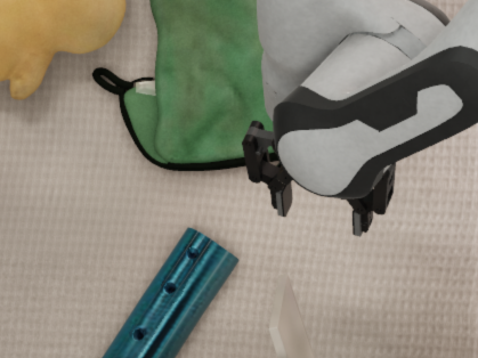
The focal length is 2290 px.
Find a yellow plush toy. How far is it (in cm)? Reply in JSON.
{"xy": [57, 3], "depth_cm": 223.4}
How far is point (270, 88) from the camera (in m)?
1.92
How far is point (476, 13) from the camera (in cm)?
165.4
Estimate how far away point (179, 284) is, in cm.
221.0
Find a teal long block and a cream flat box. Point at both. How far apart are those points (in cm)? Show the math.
Teal long block: pixel (169, 289), depth ≈ 222.4 cm
Cream flat box: pixel (298, 343), depth ≈ 206.2 cm
Difference across the image ≈ 13.4 cm
Depth difference = 222.4 - 206.2 = 16.2 cm
Straight-line distance = sqrt(difference across the image^2 + depth difference^2) = sqrt(13.4^2 + 16.2^2) = 21.0 cm
